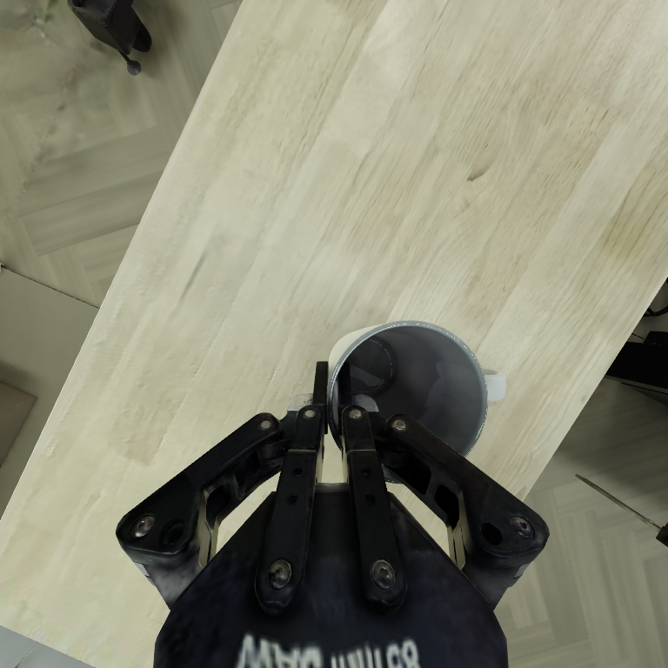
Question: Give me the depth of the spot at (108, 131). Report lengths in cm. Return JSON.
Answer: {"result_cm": 90.3}

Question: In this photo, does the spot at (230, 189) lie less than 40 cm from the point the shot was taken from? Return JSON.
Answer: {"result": true}

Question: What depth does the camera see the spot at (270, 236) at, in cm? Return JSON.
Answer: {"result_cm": 27.4}

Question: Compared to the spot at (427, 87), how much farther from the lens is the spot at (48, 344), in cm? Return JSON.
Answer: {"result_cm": 69.4}

